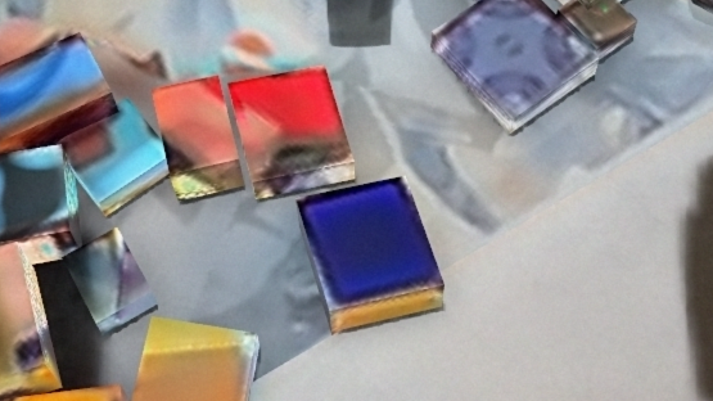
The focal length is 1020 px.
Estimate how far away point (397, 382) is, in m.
0.169
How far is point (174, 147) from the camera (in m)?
0.182
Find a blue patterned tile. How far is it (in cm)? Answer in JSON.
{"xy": [493, 57], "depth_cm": 20.0}
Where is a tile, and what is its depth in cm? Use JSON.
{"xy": [373, 280], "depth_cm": 16.9}
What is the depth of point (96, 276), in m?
0.173
